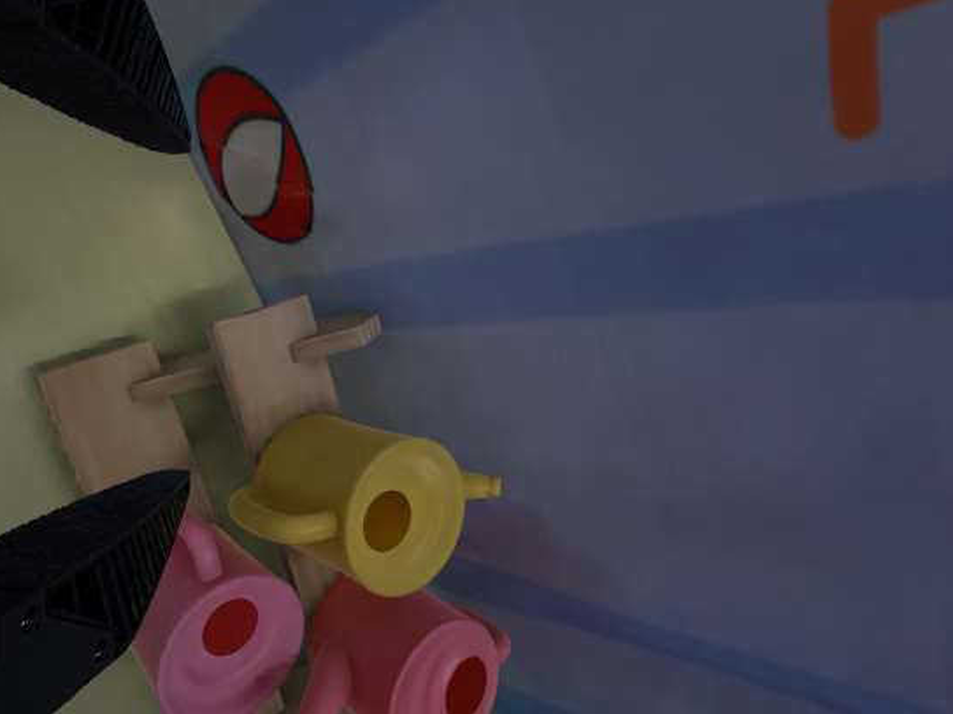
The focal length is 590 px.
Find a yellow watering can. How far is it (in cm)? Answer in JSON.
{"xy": [350, 495], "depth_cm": 34.0}
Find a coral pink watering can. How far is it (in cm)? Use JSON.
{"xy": [453, 658], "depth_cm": 39.1}
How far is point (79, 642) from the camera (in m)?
0.12
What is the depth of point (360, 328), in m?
0.44
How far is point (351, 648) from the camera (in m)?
0.40
